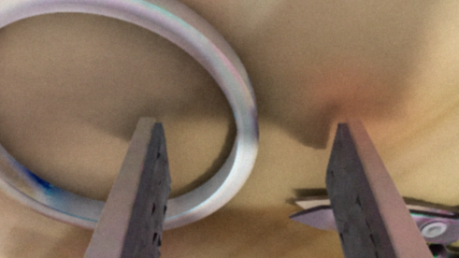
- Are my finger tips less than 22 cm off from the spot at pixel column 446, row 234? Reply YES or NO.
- YES
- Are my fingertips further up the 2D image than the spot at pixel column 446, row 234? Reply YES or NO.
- YES.
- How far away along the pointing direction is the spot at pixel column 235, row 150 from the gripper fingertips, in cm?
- Estimated 0.8 cm.
